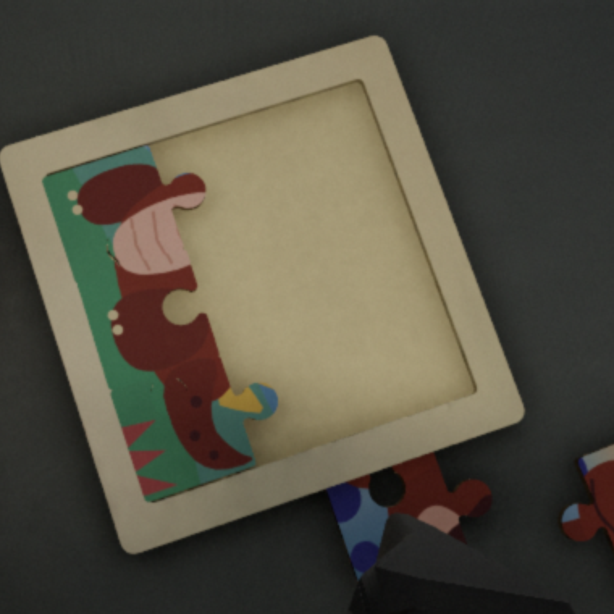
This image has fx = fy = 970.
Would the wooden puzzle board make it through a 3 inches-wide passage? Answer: No
